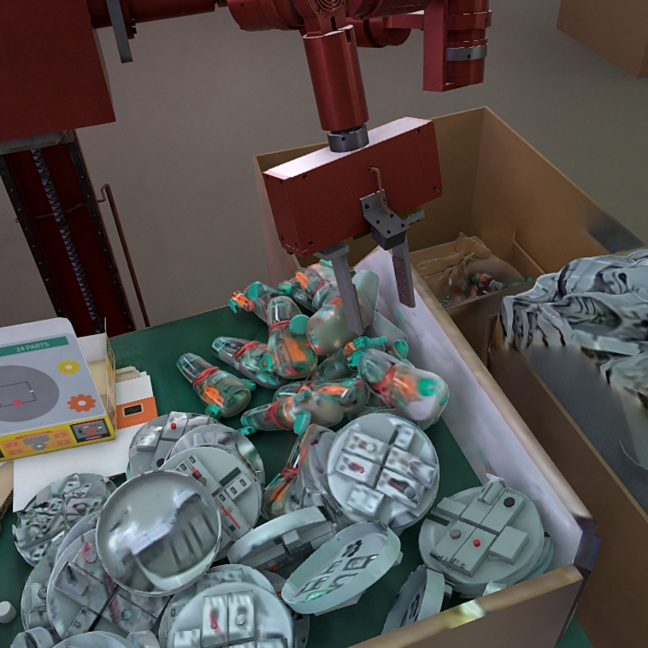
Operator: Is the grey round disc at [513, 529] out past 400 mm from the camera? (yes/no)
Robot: yes
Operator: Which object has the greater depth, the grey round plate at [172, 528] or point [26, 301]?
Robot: point [26, 301]
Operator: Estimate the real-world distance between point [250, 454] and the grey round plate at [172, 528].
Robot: 152 mm
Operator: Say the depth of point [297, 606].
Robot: 617 mm
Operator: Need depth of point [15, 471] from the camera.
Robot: 840 mm
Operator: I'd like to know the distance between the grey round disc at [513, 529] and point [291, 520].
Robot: 204 mm
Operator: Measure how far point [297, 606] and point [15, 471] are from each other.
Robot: 407 mm
